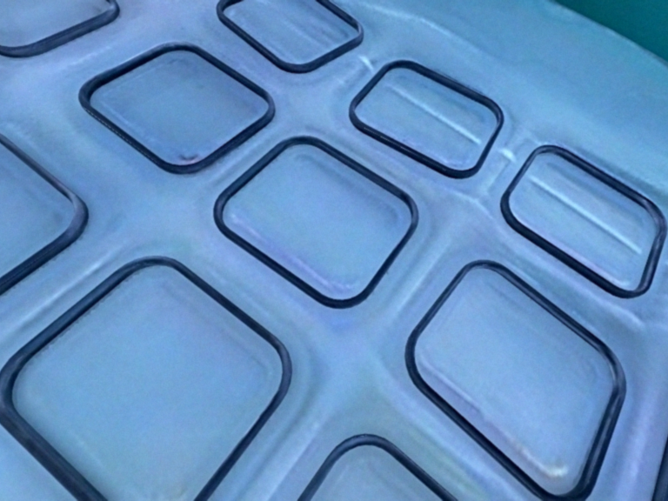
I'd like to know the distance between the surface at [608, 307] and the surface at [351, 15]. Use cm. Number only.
12.7

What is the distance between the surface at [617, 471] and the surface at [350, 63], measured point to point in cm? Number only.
12.8

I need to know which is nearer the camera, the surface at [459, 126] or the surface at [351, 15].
surface at [459, 126]

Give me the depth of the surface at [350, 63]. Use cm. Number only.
10.3

